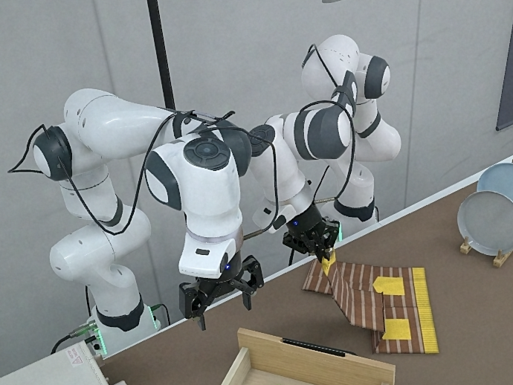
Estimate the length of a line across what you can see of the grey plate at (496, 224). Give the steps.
True size ≈ 18.0 cm
Edges: (490, 191), (490, 255)
Apparent size = 255 - 191 = 64 px
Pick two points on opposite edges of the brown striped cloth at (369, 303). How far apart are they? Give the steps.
True size ≈ 34.5 cm
Edges: (301, 288), (432, 318)
Apparent size = sqrt((432 - 301)^2 + (318 - 288)^2) = 134 px
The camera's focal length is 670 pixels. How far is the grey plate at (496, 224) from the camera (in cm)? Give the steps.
Depth = focal length * true size / apparent size = 670 * 18.0 / 64 = 188.4 cm
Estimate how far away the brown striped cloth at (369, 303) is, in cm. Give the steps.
Depth = focal length * true size / apparent size = 670 * 34.5 / 134 = 172.5 cm
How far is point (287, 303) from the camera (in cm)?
175.4
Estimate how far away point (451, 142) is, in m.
3.061
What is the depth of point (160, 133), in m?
1.203
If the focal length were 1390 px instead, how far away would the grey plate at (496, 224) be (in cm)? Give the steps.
Depth = focal length * true size / apparent size = 1390 * 18.0 / 64 = 390.9 cm
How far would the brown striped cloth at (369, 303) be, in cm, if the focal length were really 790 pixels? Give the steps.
Depth = focal length * true size / apparent size = 790 * 34.5 / 134 = 203.4 cm
